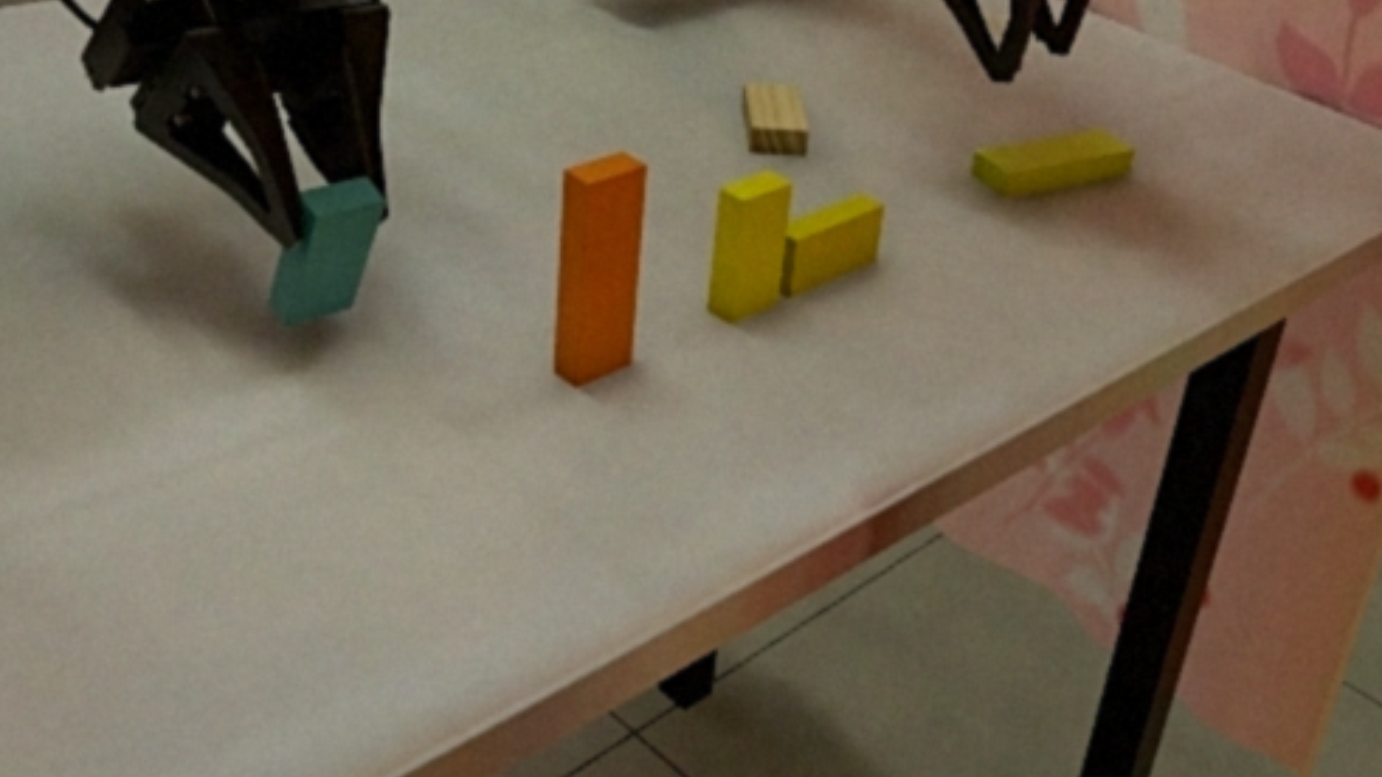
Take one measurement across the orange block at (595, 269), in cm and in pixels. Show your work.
Real size ≈ 3.2 cm
Edges: (557, 267), (638, 272)
Size in the image = √((638 - 557)² + (272 - 267)²) = 81 px
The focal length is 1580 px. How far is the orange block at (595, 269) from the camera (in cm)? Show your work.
Depth = focal length × real size / size in the image = 1580 × 3.2 / 81 = 62.4 cm
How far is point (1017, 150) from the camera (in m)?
0.828
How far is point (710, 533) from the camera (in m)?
0.542
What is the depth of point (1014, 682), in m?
1.569
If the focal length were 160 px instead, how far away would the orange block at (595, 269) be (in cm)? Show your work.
Depth = focal length × real size / size in the image = 160 × 3.2 / 81 = 6.3 cm
